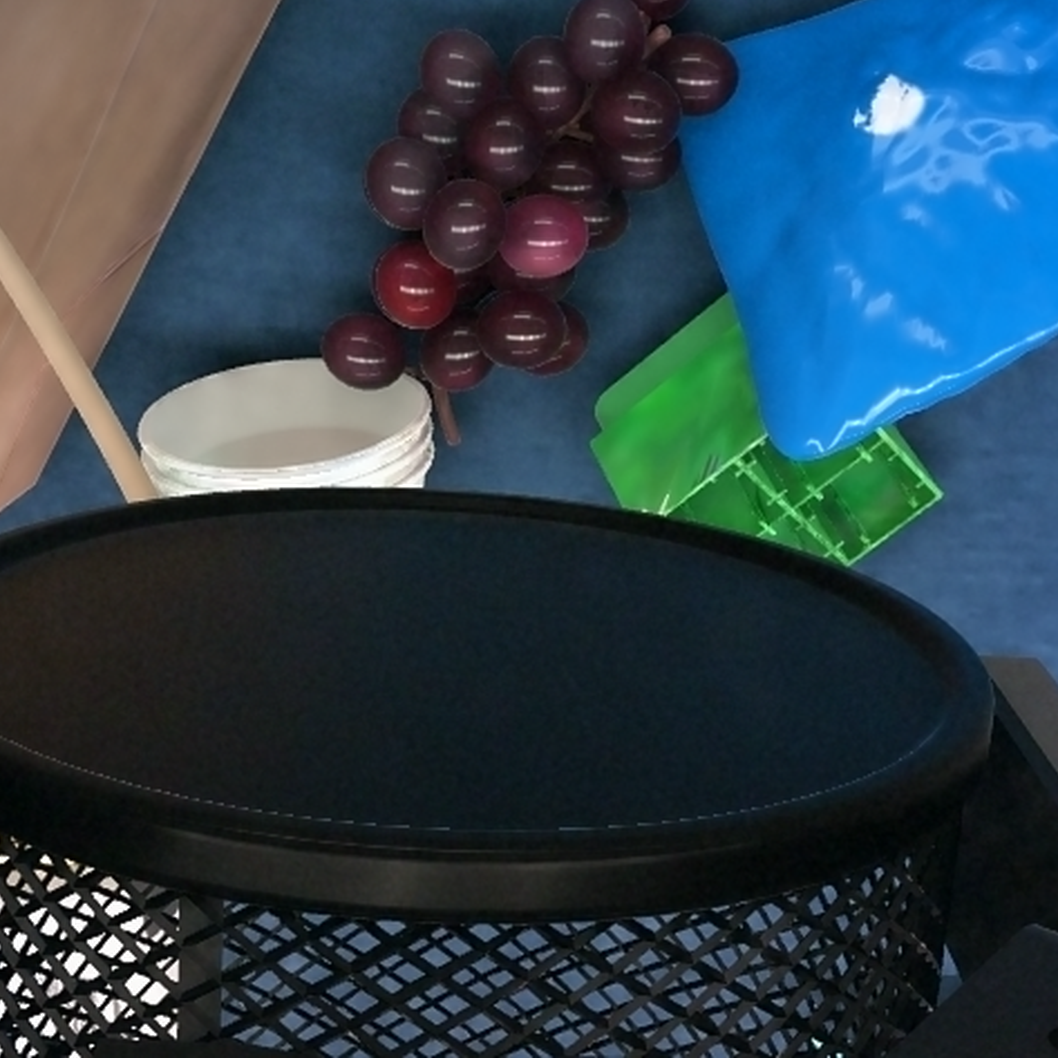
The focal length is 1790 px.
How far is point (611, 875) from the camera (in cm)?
9.9
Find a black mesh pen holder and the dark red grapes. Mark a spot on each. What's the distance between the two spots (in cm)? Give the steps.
Black mesh pen holder: pixel (251, 712), depth ≈ 11.9 cm
Dark red grapes: pixel (607, 112), depth ≈ 43.6 cm
Gap across the image ≈ 12.0 cm
Depth gap = 43.6 - 11.9 = 31.7 cm
Distance = √(gap across the image² + depth gap²) = √(12.0² + 31.7²) = 33.9 cm
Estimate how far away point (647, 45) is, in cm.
44.5
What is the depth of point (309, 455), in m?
0.509
